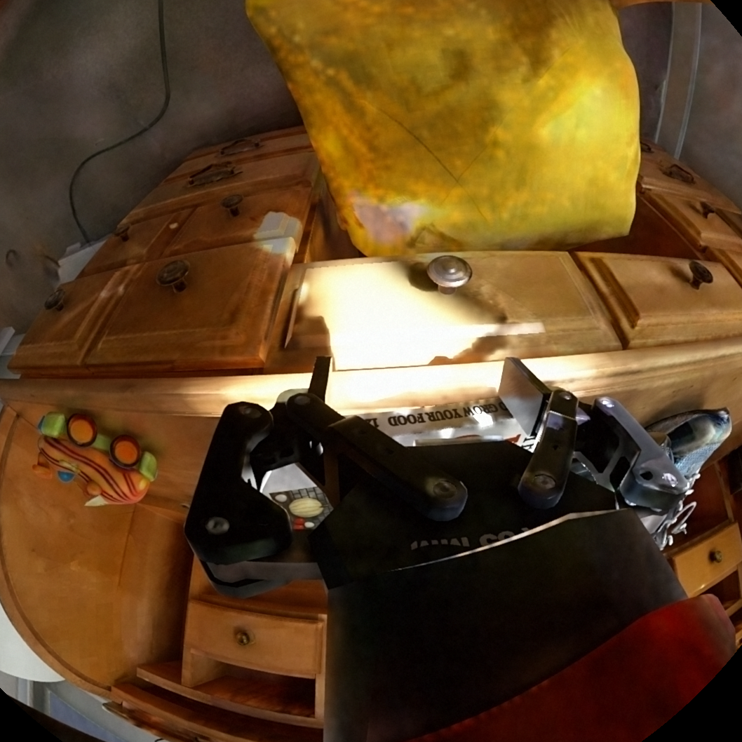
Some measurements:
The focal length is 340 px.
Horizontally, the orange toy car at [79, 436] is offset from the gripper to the left.
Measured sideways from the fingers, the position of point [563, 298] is 0.124 metres right.
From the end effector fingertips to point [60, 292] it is 0.377 metres.
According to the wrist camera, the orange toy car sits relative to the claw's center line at 0.073 metres down.
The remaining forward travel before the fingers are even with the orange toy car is 0.005 metres.
